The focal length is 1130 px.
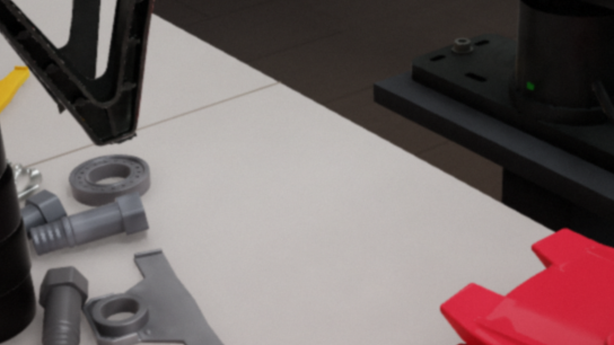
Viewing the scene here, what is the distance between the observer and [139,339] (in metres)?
0.460

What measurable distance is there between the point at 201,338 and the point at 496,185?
1.649 metres

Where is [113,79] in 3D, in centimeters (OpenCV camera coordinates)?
(-5.9, -2.8, 34.3)

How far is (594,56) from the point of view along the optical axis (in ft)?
1.860

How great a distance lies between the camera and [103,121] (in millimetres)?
347

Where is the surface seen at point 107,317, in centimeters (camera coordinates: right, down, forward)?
(-8.4, 6.1, 47.7)

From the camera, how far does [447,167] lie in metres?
2.129

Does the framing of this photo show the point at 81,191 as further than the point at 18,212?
Yes

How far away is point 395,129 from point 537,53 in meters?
1.704

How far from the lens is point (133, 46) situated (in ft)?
1.124

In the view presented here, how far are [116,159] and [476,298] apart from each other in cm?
25.3

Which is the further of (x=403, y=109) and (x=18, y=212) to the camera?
(x=403, y=109)

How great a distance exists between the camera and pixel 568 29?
562mm

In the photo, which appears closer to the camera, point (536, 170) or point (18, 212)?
point (18, 212)

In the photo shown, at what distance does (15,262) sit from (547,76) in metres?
0.285

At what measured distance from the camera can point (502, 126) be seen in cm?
60.7

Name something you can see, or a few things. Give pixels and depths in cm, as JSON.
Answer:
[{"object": "grey washer", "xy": [140, 180], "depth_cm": 56.5}, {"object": "grey bolt", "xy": [61, 343], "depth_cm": 44.1}]

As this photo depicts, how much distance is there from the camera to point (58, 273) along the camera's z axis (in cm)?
47.5
